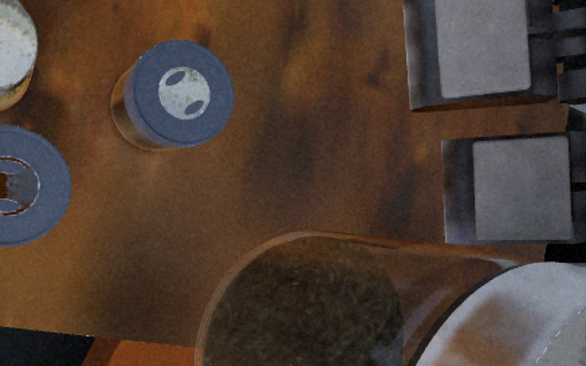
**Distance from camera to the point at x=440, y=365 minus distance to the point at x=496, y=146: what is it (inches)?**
-2.1 inches

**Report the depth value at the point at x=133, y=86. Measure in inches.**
17.9 inches

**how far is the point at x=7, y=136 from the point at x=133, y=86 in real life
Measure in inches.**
3.9 inches

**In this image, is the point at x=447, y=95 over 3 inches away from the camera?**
yes

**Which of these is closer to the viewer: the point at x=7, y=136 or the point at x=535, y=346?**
the point at x=535, y=346

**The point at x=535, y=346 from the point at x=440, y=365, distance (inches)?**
0.6 inches

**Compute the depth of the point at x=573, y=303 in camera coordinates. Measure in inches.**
3.5 inches

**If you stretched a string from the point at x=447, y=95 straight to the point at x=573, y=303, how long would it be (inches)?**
2.4 inches

